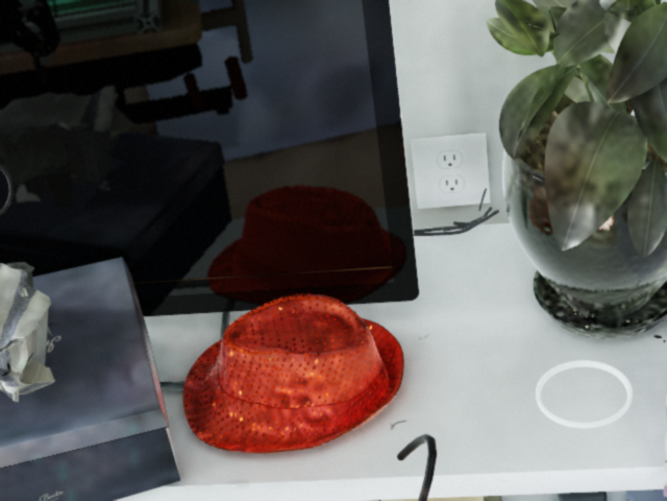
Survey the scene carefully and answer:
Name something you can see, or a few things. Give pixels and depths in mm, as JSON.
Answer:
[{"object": "red hat", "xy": [235, 391], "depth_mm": 1697}, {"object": "white ring", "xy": [562, 392], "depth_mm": 1707}]

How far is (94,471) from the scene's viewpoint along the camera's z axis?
1.622m

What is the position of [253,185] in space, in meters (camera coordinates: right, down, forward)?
(-0.092, -0.075, 1.739)

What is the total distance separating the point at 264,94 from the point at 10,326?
375 millimetres

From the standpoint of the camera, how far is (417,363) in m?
1.778

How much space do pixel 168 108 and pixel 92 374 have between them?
30.8cm

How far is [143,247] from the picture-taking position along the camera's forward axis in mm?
1800

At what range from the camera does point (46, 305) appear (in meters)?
1.617

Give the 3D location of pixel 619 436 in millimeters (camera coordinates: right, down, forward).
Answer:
(313, 204, 1644)

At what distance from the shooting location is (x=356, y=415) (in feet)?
5.604

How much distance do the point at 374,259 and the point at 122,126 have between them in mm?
338

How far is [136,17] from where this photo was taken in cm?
162.0

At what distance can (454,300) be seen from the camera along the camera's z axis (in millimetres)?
1863

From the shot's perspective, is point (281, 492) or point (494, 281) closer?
point (281, 492)

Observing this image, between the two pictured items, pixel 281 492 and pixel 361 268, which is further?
pixel 361 268

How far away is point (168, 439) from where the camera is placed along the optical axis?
162.4 cm

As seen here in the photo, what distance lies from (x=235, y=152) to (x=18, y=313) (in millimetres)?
308

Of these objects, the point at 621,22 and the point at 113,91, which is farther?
the point at 113,91
